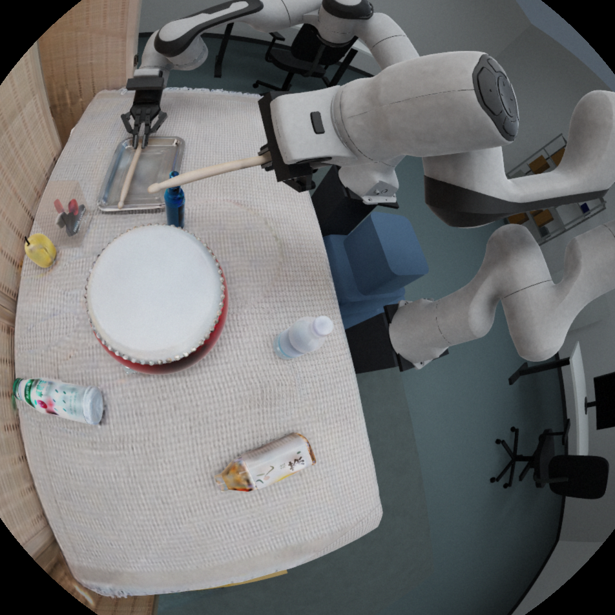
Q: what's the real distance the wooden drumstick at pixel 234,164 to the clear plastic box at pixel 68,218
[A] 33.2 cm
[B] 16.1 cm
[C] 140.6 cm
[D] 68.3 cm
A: [A]
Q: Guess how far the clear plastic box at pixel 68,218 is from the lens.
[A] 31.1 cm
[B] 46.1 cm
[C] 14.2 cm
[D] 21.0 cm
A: [A]
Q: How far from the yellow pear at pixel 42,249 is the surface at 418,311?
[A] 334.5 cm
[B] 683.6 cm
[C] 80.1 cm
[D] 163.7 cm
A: [C]
